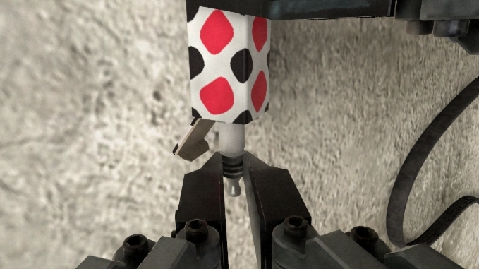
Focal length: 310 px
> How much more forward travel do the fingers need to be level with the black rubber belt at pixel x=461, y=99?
In the gripper's forward direction, the gap from the tips to the black rubber belt measures 9.3 inches.
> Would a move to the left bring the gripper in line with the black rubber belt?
No.
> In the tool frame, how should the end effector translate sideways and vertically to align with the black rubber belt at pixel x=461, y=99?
To center the black rubber belt at pixel x=461, y=99 on the tool axis, the gripper moves 11.1 inches to the right and 1.2 inches down.
